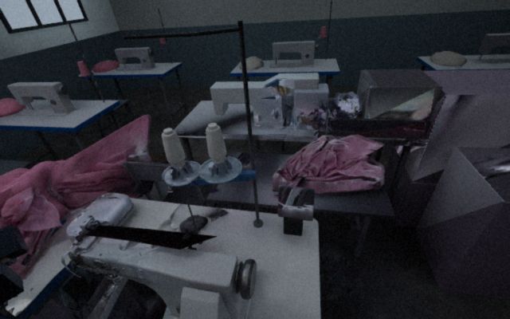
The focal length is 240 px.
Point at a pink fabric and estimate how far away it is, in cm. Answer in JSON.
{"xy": [337, 160], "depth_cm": 126.3}
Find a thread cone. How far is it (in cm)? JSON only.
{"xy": [172, 142], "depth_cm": 71.8}
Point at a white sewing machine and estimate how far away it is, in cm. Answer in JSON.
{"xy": [189, 285], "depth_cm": 55.3}
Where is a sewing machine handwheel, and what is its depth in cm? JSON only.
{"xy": [242, 285], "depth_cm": 53.1}
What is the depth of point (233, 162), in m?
0.84
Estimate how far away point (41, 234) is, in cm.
93.9
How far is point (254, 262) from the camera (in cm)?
57.2
